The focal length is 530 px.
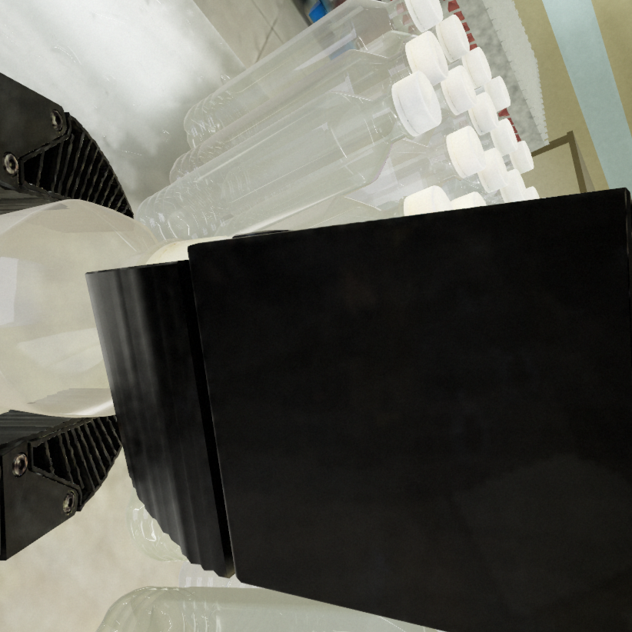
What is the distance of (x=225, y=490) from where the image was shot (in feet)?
0.133

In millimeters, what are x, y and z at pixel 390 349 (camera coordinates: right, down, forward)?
(4, 2, 32)

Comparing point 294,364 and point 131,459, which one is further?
point 131,459

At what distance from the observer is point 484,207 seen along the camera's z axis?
28 mm

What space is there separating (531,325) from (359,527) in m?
0.018

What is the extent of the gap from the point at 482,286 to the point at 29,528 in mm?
135

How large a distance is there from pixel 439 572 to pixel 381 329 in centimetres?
1.6

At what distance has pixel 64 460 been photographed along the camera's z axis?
14.1 centimetres

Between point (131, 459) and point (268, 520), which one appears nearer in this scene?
point (268, 520)

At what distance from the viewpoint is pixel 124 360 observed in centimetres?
5.3

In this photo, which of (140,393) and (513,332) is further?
(140,393)

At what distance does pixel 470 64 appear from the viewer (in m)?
0.438

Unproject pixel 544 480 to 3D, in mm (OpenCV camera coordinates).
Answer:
(13, 9, 29)

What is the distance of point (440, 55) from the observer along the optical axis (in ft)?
1.051

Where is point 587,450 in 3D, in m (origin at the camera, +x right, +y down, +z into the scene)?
(0.014, 0.007, 0.028)

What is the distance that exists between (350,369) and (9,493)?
0.118 m

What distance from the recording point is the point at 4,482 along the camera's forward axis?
4.67 inches

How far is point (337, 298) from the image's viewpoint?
0.033 m

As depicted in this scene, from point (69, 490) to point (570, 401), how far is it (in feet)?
0.482

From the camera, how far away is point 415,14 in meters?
0.343
